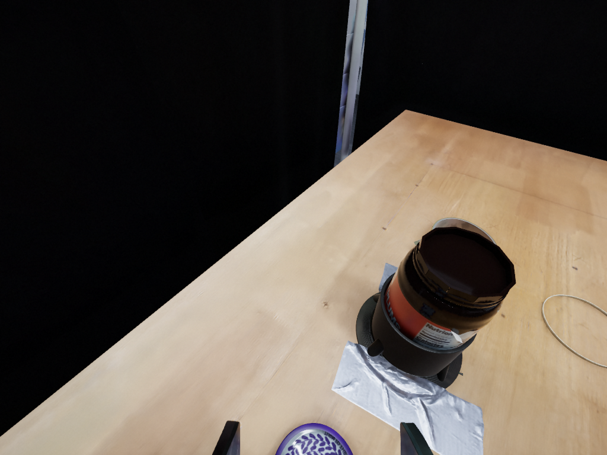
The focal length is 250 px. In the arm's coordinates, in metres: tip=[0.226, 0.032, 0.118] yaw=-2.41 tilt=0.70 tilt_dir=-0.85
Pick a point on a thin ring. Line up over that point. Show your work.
Thin ring: pixel (561, 342)
Going straight down, the gripper lands at: (313, 436)
Gap right in the image ~ 0.259 m
Gap up in the image ~ 0.074 m
Image right, in the arm's axes = (cos(yaw), sin(yaw)) = (cos(-2.41), sin(-2.41)) = (-0.744, -0.668)
Image up, in the arm's axes = (-sin(yaw), cos(yaw)) = (0.668, -0.744)
Move = gap right * image right + gap up * image up = 0.259 * (-0.744, -0.668) + 0.074 * (0.668, -0.744) = (-0.143, -0.228) m
Target = tip + move = (0.226, 0.032) + (-0.143, -0.228) = (0.083, -0.196) m
Distance to move = sqrt((-0.143)**2 + (-0.228)**2) = 0.269 m
Lined up already (within 0.02 m)? 0.269 >= 0.02, so no
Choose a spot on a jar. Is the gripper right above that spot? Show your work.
Jar: pixel (419, 296)
Going straight down, the gripper lands at: (313, 436)
Gap right in the image ~ 0.071 m
Gap up in the image ~ 0.066 m
Image right, in the arm's axes = (cos(yaw), sin(yaw)) = (cos(-2.41), sin(-2.41)) = (-0.744, -0.668)
Image up, in the arm's axes = (-sin(yaw), cos(yaw)) = (0.668, -0.744)
Move = gap right * image right + gap up * image up = 0.071 * (-0.744, -0.668) + 0.066 * (0.668, -0.744) = (-0.009, -0.097) m
Target = tip + move = (0.226, 0.032) + (-0.009, -0.097) = (0.217, -0.065) m
Distance to move = sqrt((-0.009)**2 + (-0.097)**2) = 0.097 m
Lined up (within 0.02 m)? 0.097 >= 0.02, so no
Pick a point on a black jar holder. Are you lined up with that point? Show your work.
Black jar holder: pixel (394, 345)
Going straight down, the gripper lands at: (313, 436)
Gap right in the image ~ 0.070 m
Gap up in the image ~ 0.057 m
Image right, in the arm's axes = (cos(yaw), sin(yaw)) = (cos(-2.41), sin(-2.41)) = (-0.744, -0.668)
Image up, in the arm's axes = (-sin(yaw), cos(yaw)) = (0.668, -0.744)
Move = gap right * image right + gap up * image up = 0.070 * (-0.744, -0.668) + 0.057 * (0.668, -0.744) = (-0.014, -0.089) m
Target = tip + move = (0.226, 0.032) + (-0.014, -0.089) = (0.212, -0.057) m
Distance to move = sqrt((-0.014)**2 + (-0.089)**2) = 0.090 m
Lined up (within 0.02 m)? 0.090 >= 0.02, so no
